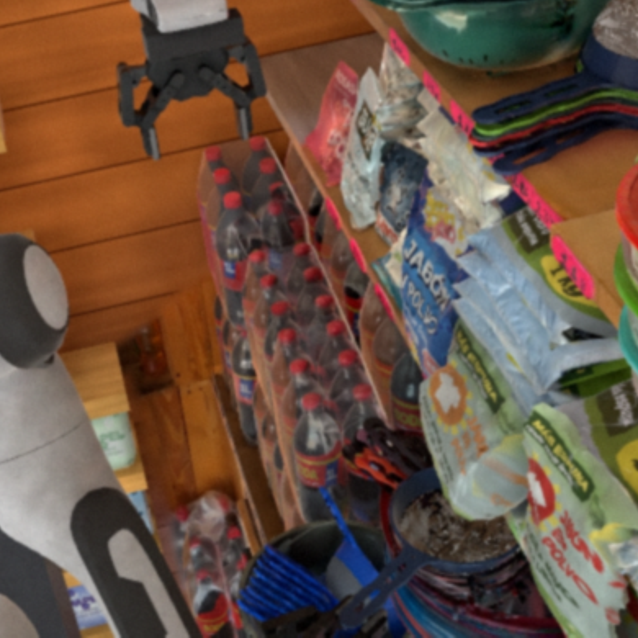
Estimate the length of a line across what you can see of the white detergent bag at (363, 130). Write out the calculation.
Real span: about 21.2 cm
Edges: (357, 225), (368, 67)
Apparent span = sqrt((368 - 357)^2 + (225 - 67)^2) = 158 px
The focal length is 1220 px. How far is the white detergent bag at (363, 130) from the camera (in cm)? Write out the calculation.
Distance from the camera = focal length * real span / apparent span = 1220 * 21.2 / 158 = 163.7 cm
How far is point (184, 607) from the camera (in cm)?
98.2
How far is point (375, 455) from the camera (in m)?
1.432
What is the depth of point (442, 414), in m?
1.194
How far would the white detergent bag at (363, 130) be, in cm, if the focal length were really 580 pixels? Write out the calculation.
Distance from the camera = focal length * real span / apparent span = 580 * 21.2 / 158 = 77.8 cm
